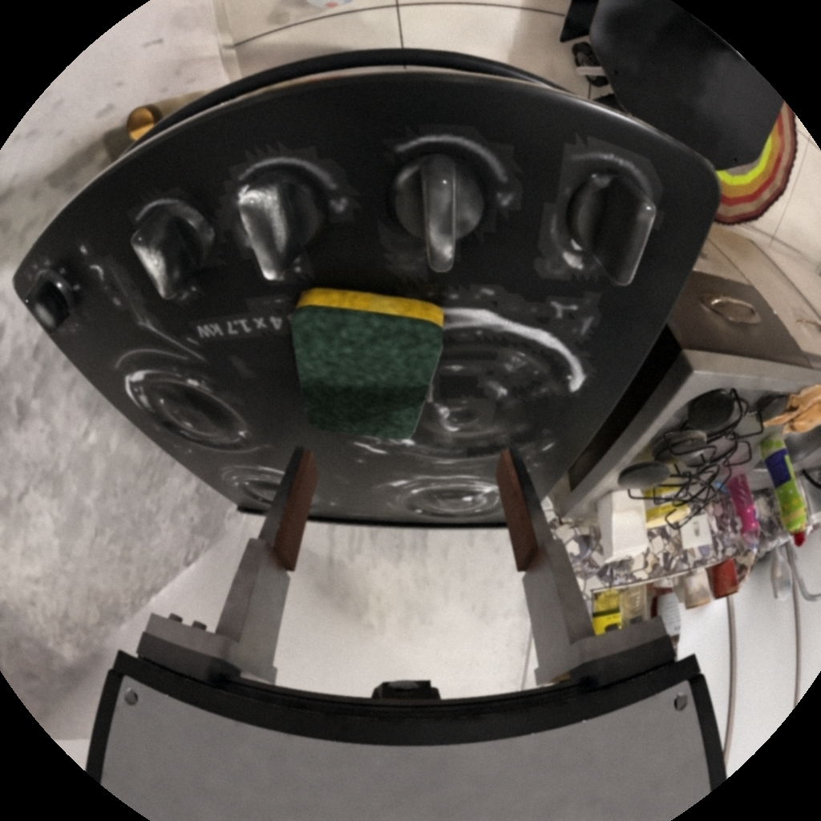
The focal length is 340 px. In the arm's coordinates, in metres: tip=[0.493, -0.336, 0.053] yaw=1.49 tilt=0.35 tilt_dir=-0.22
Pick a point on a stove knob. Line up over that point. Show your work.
Stove knob: pixel (289, 199)
Where the gripper would land: (413, 356)
Error right in the image: about -0.051 m
Error up in the image: about 0.077 m
Image right, in the arm's axes = (cos(yaw), sin(yaw)) = (cos(1.49), sin(1.49)) = (0.081, 0.997)
Image up, in the arm's axes = (-sin(yaw), cos(yaw)) = (-0.997, 0.081)
Move = error right * image right + error up * image up = -0.051 * (0.081, 0.997) + 0.077 * (-0.997, 0.081) = (-0.081, -0.045) m
Goal = tip + move = (0.493, -0.336) + (-0.081, -0.045) = (0.412, -0.381) m
Distance to move = sqrt((-0.081)^2 + (-0.045)^2) = 0.093 m
Lined up before moving (within 0.02 m)? 0.093 >= 0.02, so no
